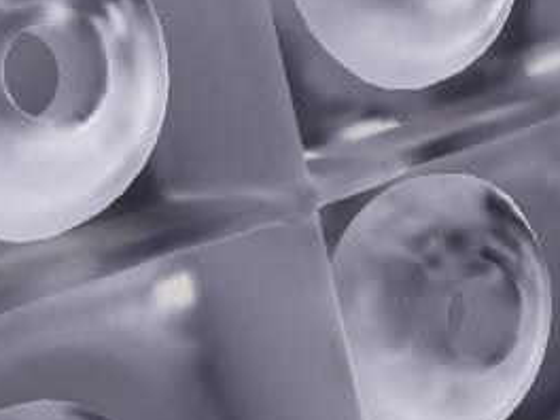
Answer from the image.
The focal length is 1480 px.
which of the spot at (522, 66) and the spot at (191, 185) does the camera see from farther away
the spot at (522, 66)

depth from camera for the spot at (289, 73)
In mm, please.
roughly 196 mm

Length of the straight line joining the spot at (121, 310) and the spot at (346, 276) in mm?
roughly 31 mm

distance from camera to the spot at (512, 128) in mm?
roughly 202 mm

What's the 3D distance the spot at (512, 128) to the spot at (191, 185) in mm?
roughly 45 mm

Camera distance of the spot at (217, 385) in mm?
roughly 192 mm

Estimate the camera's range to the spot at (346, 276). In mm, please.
roughly 196 mm

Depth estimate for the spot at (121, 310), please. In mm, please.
roughly 184 mm

